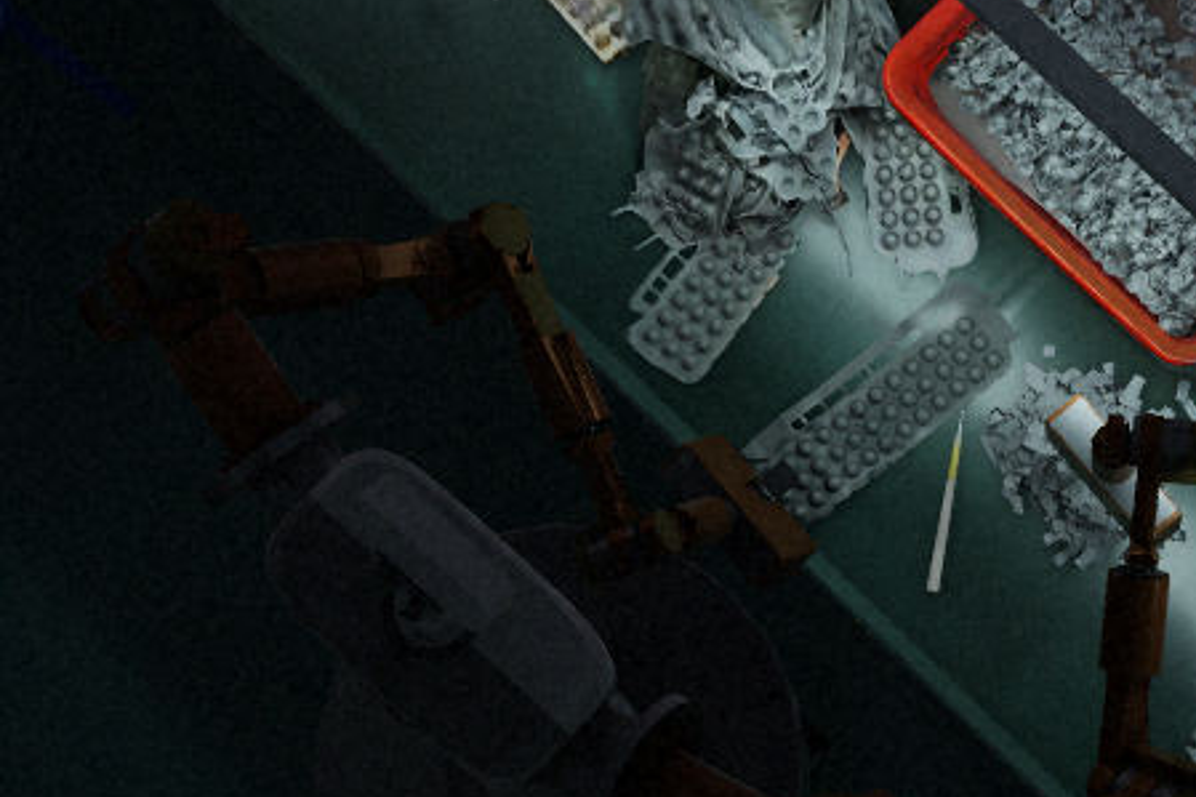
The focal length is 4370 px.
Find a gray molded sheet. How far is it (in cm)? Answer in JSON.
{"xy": [930, 377], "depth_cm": 449.6}
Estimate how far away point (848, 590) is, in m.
4.457
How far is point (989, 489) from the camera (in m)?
4.470
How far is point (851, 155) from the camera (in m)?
4.555
